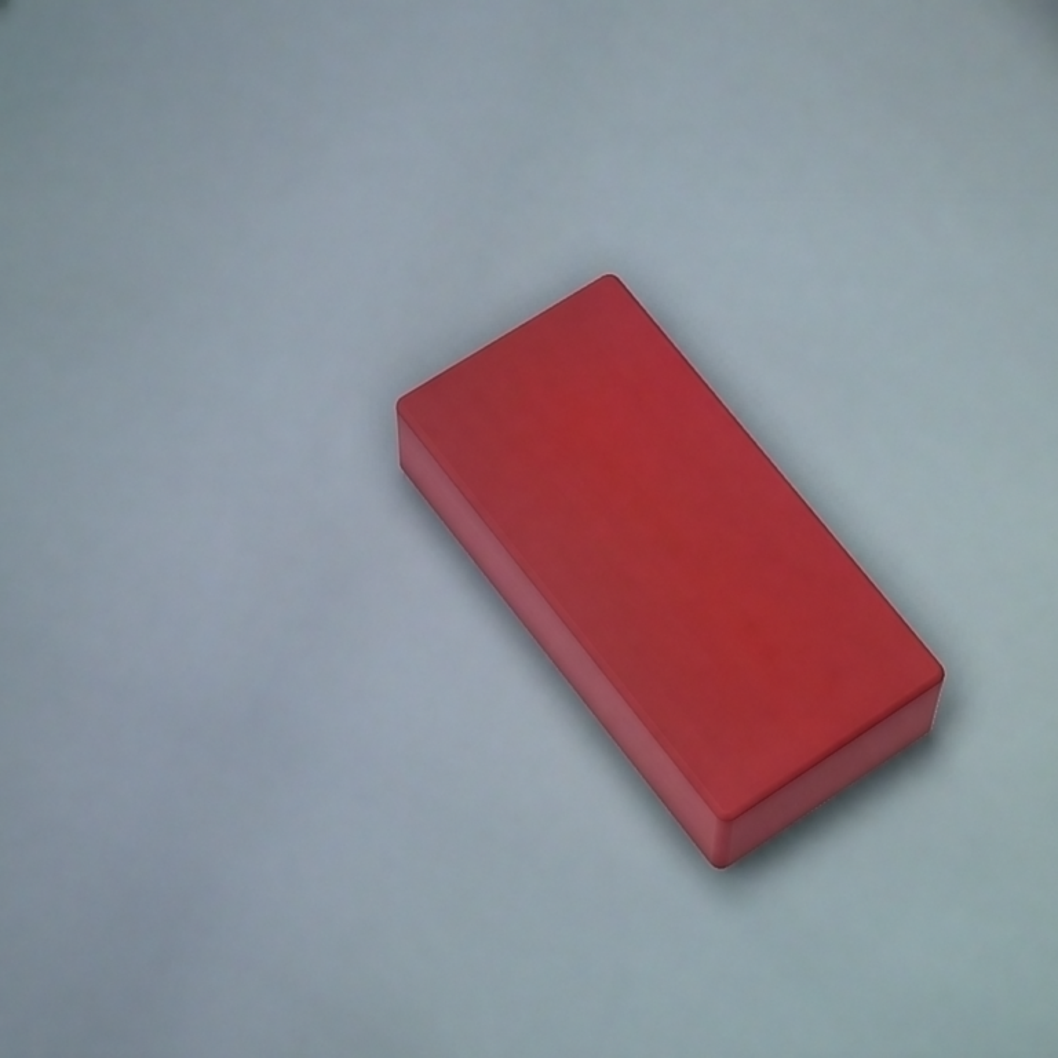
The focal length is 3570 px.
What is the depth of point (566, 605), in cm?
36.9
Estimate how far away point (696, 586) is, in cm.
37.1
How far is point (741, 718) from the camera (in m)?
0.36
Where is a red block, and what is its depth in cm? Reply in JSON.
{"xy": [683, 553], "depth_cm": 37.3}
